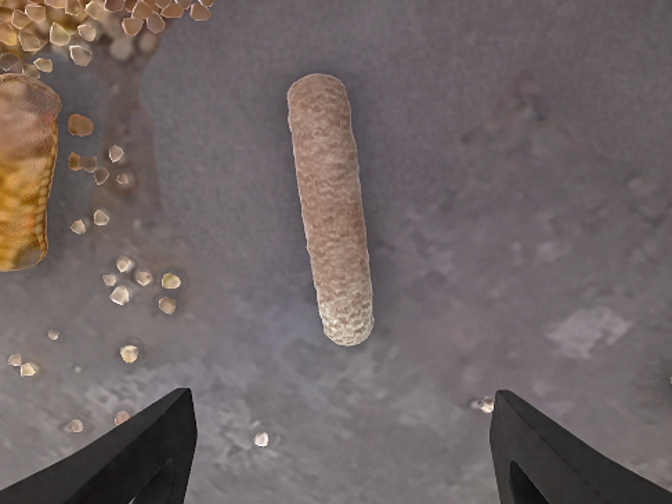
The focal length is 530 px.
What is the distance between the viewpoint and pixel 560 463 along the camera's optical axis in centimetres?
7.9

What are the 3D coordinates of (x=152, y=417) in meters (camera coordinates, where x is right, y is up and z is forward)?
(-0.033, -0.030, 0.096)

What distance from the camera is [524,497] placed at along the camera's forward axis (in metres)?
0.099

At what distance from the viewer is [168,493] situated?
10.2cm

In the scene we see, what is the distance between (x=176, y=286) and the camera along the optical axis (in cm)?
24.4

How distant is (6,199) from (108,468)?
16.8 centimetres

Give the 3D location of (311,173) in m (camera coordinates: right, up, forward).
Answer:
(-0.009, 0.031, 0.207)

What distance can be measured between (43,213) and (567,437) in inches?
8.59

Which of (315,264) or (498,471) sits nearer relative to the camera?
(498,471)

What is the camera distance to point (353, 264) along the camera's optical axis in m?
0.215

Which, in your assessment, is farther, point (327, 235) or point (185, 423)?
point (327, 235)

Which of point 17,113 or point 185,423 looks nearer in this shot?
point 185,423

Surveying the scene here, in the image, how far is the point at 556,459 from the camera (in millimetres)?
80

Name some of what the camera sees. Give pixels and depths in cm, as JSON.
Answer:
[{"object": "bare corn cob", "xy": [332, 187], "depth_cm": 20.6}]

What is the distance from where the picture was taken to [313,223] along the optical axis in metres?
0.212

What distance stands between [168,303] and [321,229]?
8.5 centimetres

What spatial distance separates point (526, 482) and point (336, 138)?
14.0cm

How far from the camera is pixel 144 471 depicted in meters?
0.090
